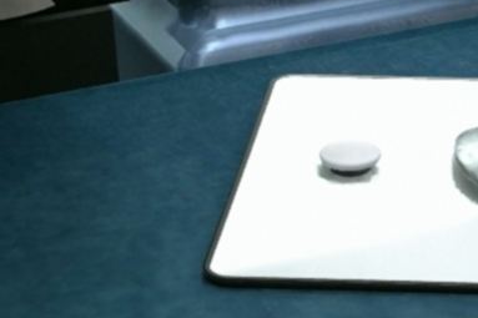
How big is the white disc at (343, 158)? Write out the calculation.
Physical size ≈ 2.9 cm
Edges: (319, 158), (380, 158)
Size in pixels = 380 - 319 = 61 px
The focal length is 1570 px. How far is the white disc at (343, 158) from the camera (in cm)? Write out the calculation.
Depth = focal length · physical size / size in pixels = 1570 · 2.9 / 61 = 74.6 cm
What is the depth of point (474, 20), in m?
0.943
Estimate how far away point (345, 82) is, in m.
0.848
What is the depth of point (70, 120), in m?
0.817
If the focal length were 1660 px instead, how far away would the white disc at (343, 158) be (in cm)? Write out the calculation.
Depth = focal length · physical size / size in pixels = 1660 · 2.9 / 61 = 78.9 cm
